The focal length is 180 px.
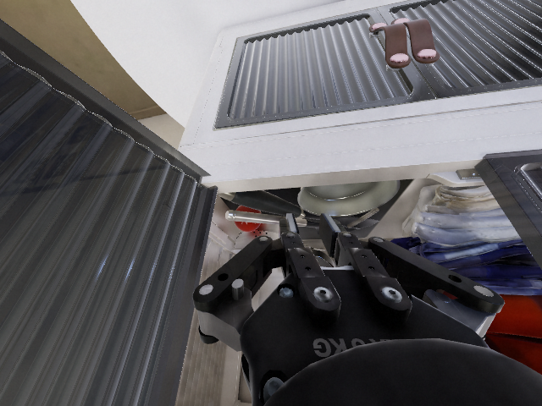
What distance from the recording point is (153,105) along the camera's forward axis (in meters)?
1.211

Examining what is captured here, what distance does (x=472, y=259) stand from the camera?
163mm

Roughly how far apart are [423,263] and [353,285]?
44mm

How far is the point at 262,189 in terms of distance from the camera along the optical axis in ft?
0.510

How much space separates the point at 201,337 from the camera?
81 mm

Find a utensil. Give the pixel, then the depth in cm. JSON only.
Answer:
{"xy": [240, 216], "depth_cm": 18.5}

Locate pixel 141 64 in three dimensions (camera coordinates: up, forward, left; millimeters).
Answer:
(269, 357, 252)

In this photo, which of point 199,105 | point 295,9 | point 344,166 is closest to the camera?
point 344,166

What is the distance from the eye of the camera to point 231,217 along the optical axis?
0.588 ft

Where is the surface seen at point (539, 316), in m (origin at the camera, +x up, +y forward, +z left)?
(-0.082, 0.132, -0.193)

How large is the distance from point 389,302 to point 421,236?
16.1cm

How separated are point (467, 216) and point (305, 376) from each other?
21.7 cm

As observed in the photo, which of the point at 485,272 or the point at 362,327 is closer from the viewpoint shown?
the point at 362,327

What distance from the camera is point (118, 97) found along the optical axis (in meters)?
1.172

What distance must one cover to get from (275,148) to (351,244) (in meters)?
0.094

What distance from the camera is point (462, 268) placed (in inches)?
6.34

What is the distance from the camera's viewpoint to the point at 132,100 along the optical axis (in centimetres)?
118.4

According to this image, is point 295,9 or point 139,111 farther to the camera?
point 139,111
